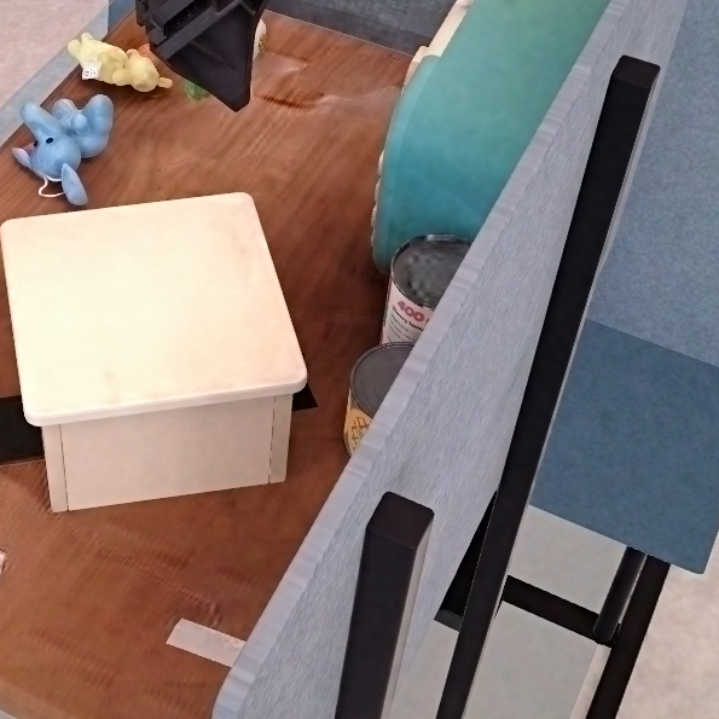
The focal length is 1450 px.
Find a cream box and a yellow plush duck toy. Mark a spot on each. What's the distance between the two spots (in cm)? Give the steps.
Cream box: pixel (172, 303), depth ≈ 79.3 cm
Yellow plush duck toy: pixel (137, 63), depth ≈ 106.0 cm
Difference in the image plane ≈ 17.5 cm
Depth difference = 106.0 − 79.3 = 26.7 cm
Total distance = √(difference in the image plane² + depth difference²) = √(17.5² + 26.7²) = 31.9 cm
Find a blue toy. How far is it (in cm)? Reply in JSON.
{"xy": [58, 129], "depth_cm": 99.1}
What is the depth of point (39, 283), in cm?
80.2
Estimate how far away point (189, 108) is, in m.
1.062
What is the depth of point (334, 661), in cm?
58.9
